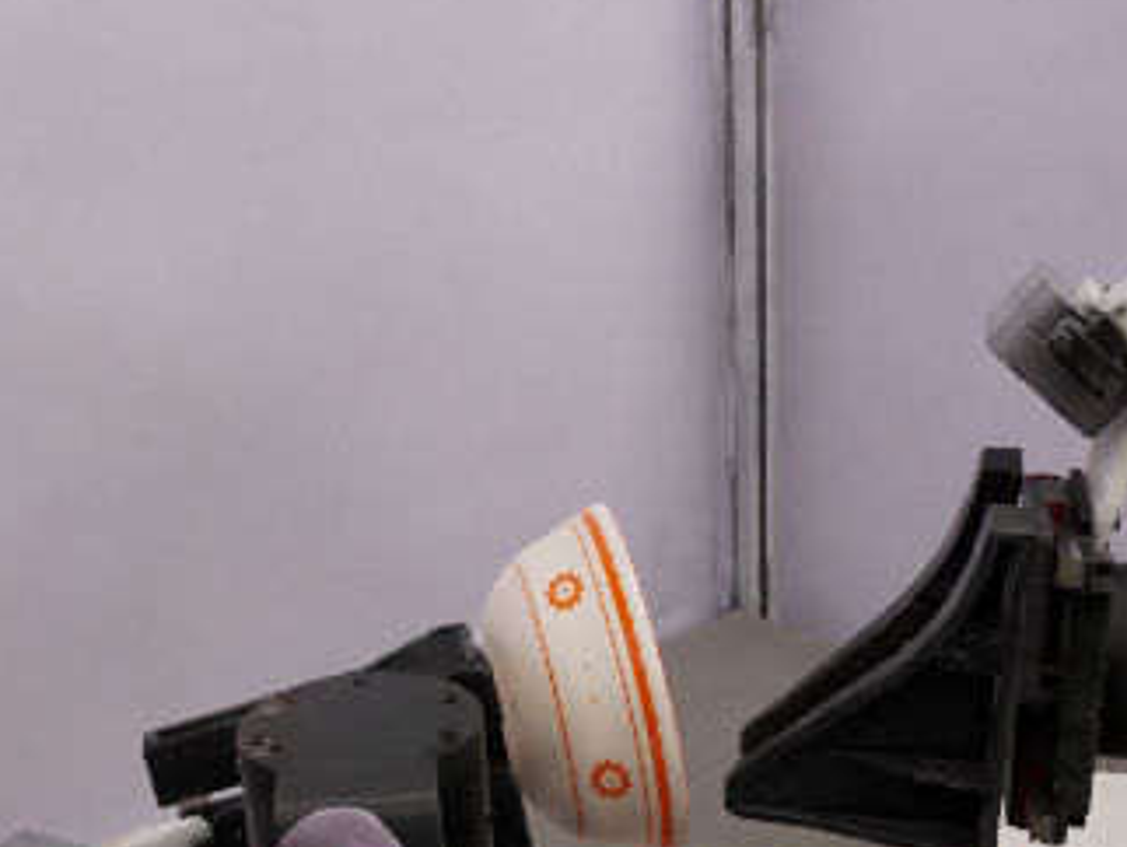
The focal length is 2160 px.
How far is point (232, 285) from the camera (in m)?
1.132
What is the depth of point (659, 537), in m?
1.404
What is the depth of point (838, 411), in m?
1.356
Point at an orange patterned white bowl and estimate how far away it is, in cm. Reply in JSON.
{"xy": [593, 757], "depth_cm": 65.4}
